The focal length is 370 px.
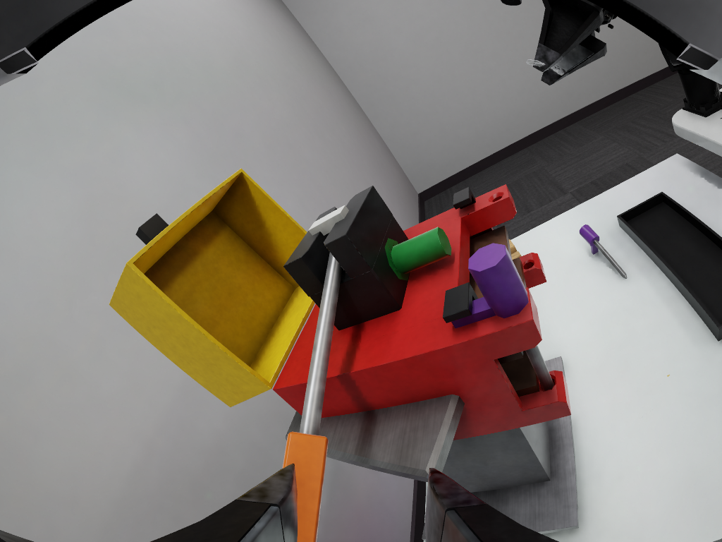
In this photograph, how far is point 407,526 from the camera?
33.23 inches

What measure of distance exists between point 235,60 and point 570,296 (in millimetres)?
1335

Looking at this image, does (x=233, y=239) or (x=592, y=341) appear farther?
(x=592, y=341)

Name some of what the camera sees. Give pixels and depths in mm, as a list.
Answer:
- orange-handled rod [308, 456]: 128 mm
- green cylinder [410, 249]: 201 mm
- tray [668, 241]: 350 mm

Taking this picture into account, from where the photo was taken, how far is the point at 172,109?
0.775 m

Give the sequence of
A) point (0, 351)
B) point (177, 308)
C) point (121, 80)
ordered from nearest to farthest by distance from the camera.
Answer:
point (177, 308)
point (0, 351)
point (121, 80)

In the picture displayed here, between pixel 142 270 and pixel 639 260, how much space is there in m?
0.510

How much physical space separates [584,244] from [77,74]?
96.6 centimetres

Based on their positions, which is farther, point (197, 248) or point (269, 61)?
point (269, 61)

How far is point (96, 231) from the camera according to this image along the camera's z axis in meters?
0.495

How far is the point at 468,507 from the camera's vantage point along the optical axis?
6.5cm

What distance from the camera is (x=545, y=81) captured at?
0.296 meters

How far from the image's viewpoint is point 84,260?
459 mm

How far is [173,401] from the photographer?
19.68 inches

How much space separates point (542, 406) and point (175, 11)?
1.421 metres

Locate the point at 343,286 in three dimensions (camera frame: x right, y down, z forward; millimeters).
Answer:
(-9, 8, 196)

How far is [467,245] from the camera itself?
0.227 metres

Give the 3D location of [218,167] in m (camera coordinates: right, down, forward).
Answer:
(-0.352, -0.255, 0.853)
